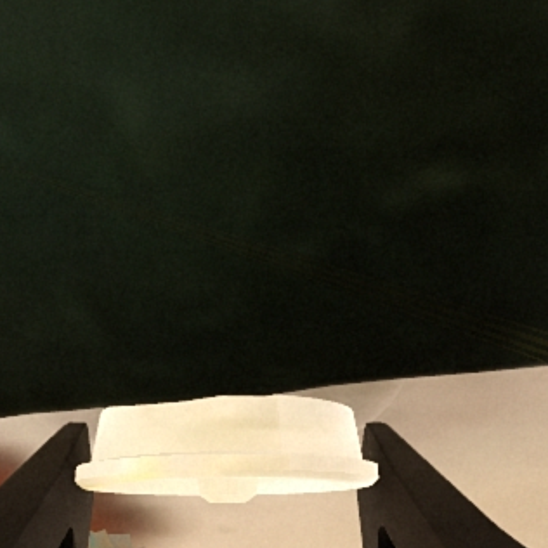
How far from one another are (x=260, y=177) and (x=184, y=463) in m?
0.043

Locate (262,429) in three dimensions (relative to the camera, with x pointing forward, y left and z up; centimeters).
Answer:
(8.7, 0.1, -1.9)

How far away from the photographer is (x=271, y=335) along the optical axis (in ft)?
0.220

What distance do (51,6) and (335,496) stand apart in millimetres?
129

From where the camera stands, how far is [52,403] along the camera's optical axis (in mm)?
74

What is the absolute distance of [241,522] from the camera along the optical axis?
0.159m

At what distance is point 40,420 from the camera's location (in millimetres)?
123

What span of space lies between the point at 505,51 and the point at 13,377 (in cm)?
5.2

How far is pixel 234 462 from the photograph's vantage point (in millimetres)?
83

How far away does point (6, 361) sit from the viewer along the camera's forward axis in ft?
0.223

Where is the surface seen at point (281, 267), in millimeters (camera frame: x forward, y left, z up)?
(60, -1, 0)

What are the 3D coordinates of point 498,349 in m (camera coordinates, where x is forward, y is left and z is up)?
(0.071, -0.022, -0.007)

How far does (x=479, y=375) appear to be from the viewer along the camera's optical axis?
0.120 m

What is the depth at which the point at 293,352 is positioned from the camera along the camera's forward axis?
0.227 ft

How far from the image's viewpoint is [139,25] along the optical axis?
4.3 cm
